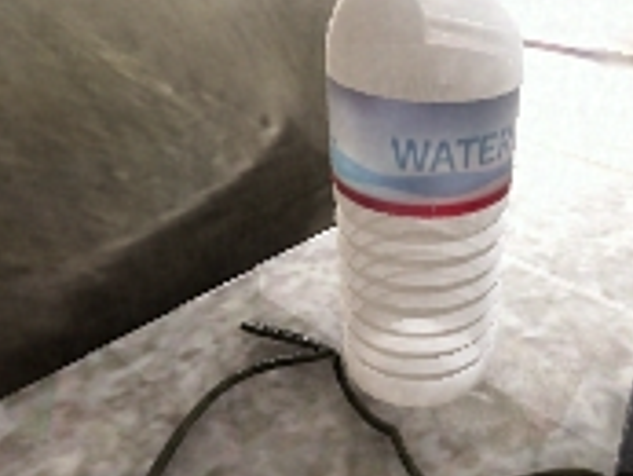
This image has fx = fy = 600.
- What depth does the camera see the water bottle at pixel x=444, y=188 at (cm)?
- Roughly 18.7 cm.
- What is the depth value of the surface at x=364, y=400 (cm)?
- It's 25.3 cm away.
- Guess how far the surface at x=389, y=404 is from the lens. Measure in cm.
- The camera is 24.9 cm from the surface at x=389, y=404.
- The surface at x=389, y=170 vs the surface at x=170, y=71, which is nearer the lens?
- The nearer one is the surface at x=389, y=170.
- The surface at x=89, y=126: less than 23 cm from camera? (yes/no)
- no
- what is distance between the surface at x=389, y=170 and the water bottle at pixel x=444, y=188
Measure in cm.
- Around 1.8 cm.
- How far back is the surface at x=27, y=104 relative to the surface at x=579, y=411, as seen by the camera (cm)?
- It's 5.4 cm deeper.
